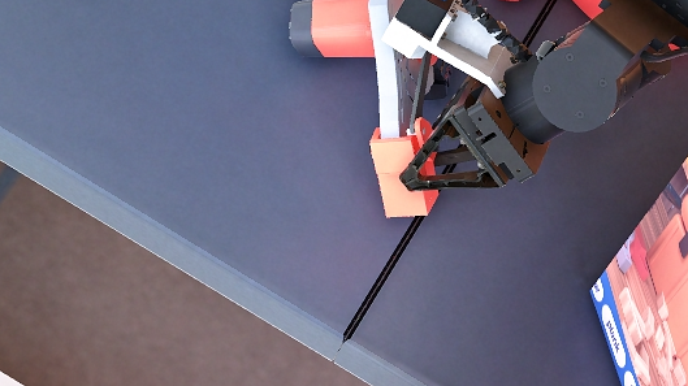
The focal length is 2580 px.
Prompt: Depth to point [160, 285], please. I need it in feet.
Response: about 8.5 feet

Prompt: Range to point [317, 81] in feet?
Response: about 6.2 feet

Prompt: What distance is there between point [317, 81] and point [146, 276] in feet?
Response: about 2.4 feet

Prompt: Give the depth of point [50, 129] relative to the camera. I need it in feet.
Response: about 5.9 feet

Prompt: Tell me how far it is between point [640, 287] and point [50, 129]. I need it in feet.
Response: about 1.4 feet

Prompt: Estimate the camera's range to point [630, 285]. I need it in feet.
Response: about 5.9 feet

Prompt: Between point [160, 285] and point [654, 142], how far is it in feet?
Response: about 2.6 feet

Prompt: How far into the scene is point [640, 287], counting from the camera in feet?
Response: about 5.8 feet

